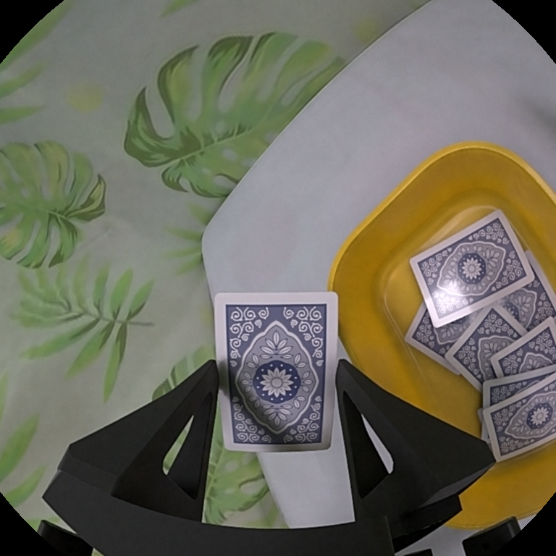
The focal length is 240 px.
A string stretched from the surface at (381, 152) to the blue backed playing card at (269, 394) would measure 22.1 cm.
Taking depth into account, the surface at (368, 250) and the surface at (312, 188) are 12.4 cm apart.
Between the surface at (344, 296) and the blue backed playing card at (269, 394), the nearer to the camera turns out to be the blue backed playing card at (269, 394).
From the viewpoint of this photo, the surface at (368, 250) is 16.8 cm away.
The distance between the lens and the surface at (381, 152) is 19.4 cm.
